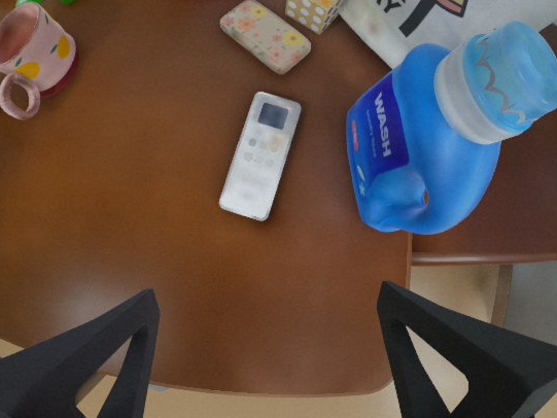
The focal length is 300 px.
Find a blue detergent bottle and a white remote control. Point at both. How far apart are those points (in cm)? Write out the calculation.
Blue detergent bottle: at (413, 145), depth ≈ 18.5 cm
White remote control: at (245, 175), depth ≈ 31.3 cm
Offset in the image plane ≈ 11.9 cm
Depth offset = 31.3 - 18.5 = 12.8 cm
Distance = √(offset in the image plane² + depth offset²) = √(11.9² + 12.8²) = 17.5 cm
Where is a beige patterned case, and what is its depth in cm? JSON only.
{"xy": [281, 54], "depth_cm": 31.4}
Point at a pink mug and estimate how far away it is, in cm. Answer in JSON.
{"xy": [32, 49], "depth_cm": 24.9}
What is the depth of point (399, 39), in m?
0.273
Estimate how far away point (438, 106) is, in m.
0.154
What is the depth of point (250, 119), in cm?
31.5
